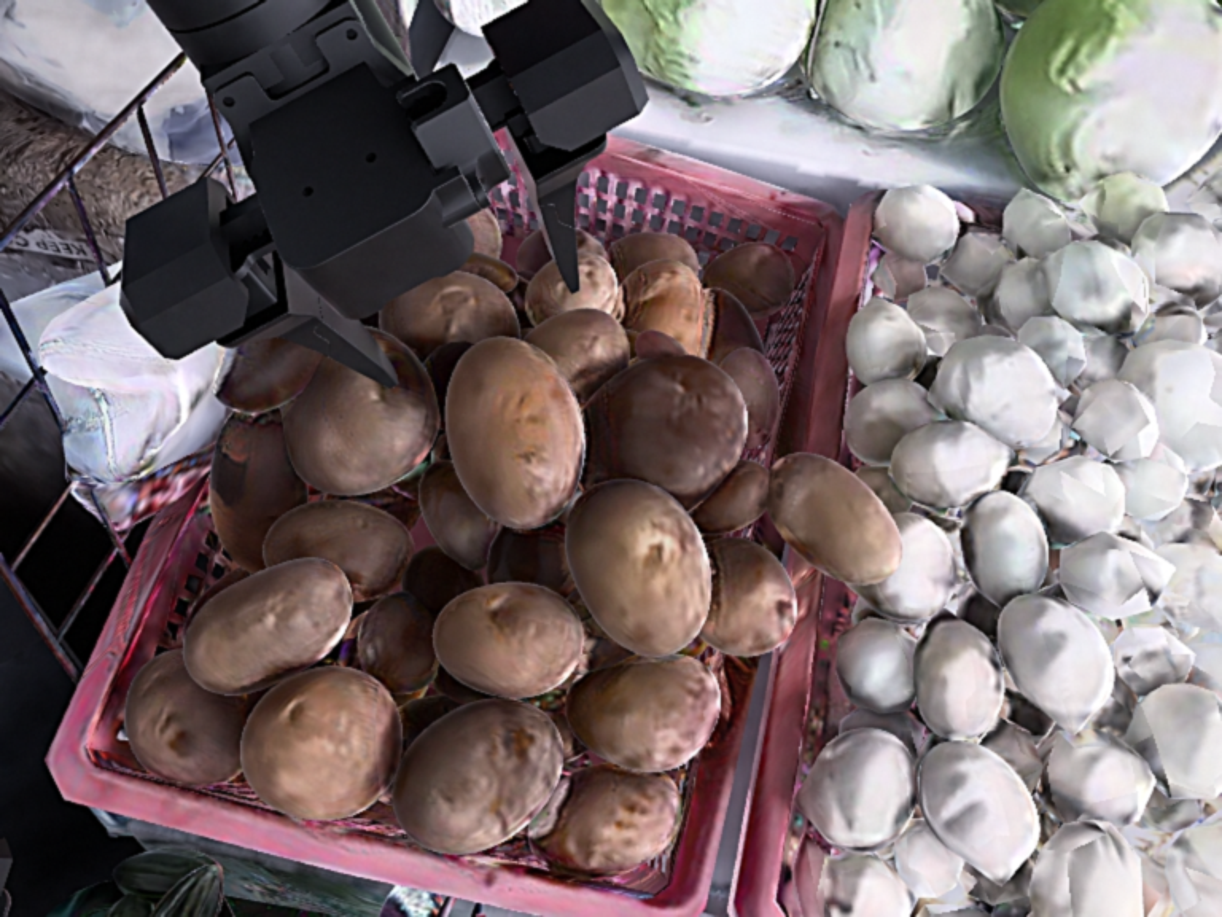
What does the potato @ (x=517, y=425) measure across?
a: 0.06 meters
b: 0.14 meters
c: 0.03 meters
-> a: 0.06 meters
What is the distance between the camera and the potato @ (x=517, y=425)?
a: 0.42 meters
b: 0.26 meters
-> a: 0.42 meters
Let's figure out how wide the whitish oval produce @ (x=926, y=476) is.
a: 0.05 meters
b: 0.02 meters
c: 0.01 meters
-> a: 0.05 meters
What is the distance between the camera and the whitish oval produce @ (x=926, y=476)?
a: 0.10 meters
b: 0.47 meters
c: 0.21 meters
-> b: 0.47 meters
